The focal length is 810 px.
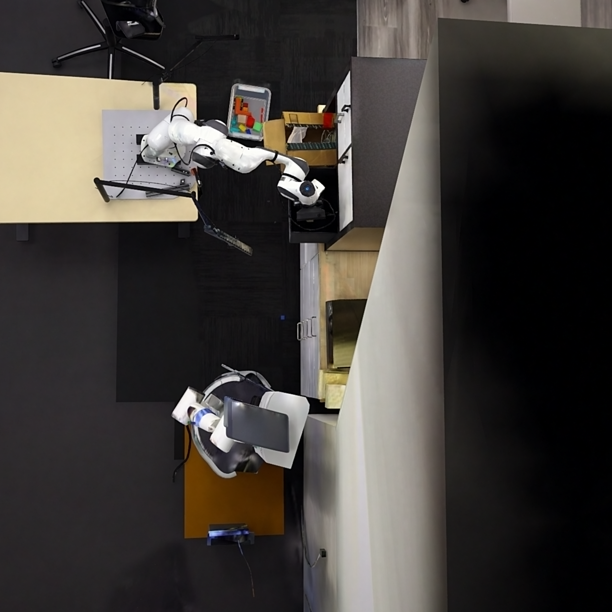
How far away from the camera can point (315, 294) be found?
437.7cm

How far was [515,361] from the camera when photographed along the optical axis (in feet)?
7.673

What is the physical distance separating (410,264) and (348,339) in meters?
1.458

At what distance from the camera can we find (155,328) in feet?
16.228

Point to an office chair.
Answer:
(142, 17)

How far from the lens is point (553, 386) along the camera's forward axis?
2350mm

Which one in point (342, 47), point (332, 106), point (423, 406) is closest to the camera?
point (423, 406)

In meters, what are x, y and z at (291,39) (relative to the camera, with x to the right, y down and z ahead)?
(-0.094, -1.721, 5.223)

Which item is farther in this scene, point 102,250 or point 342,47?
point 342,47

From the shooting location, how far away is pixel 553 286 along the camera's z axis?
2.375 meters

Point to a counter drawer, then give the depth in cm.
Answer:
(302,317), 487.8 cm

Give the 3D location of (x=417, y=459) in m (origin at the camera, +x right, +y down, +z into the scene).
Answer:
(0.352, 0.485, 2.554)

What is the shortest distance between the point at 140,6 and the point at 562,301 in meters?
3.169

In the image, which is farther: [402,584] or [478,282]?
[402,584]

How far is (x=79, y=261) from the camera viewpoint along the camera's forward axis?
491.0 cm

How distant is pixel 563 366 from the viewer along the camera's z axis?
2.360 m

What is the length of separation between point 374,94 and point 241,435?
161.2 centimetres

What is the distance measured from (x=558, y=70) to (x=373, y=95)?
4.085 feet

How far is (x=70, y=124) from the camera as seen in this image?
13.497ft
